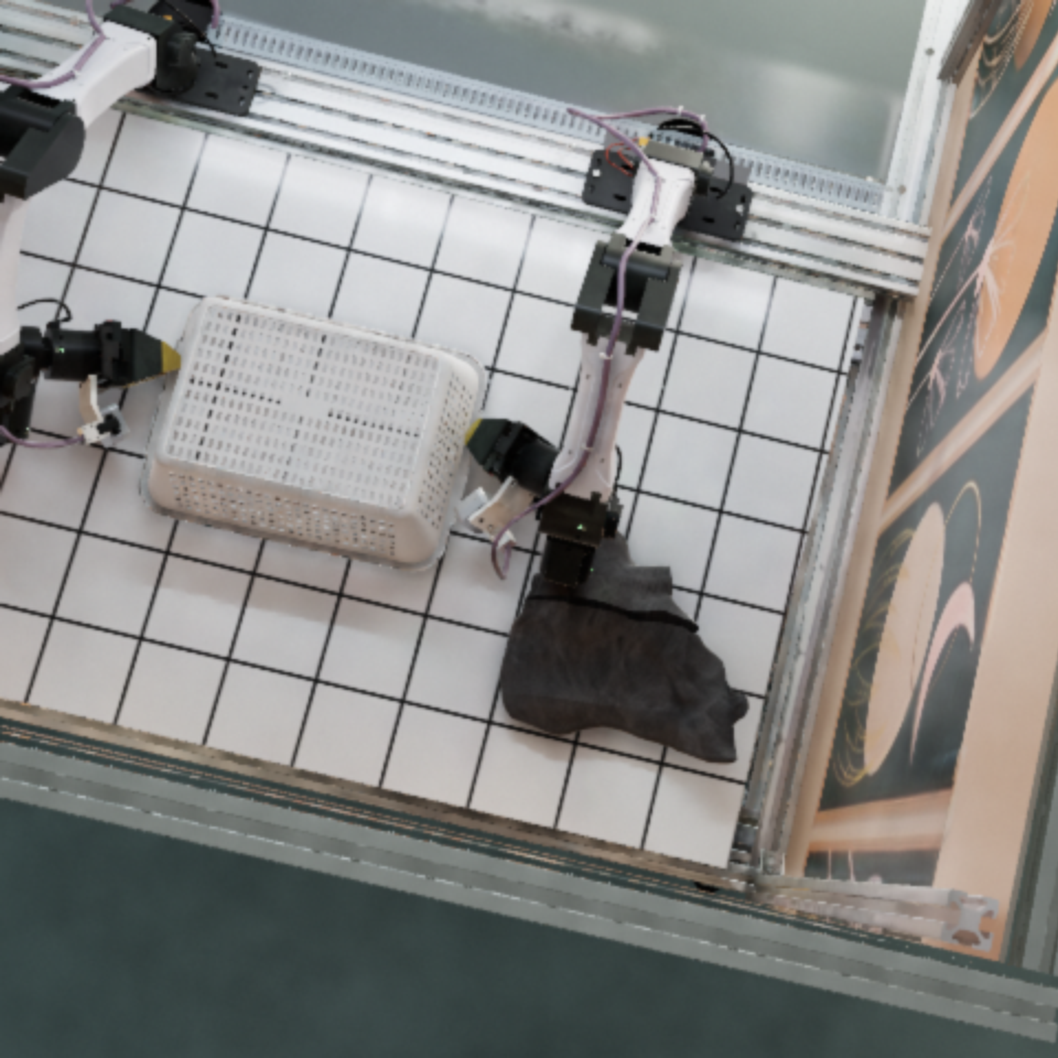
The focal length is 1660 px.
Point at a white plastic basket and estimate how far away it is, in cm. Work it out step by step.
Pixel: (424, 547)
Opposite edges: (159, 396), (469, 470)
Size in pixels = sqrt((469 - 159)^2 + (470 - 396)^2) = 319 px
Real size: about 35.9 cm
Distance from the camera = focal length * real size / size in pixels = 1660 * 35.9 / 319 = 186.8 cm
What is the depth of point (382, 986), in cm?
255.3
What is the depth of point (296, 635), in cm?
187.4
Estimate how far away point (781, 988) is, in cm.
260.5
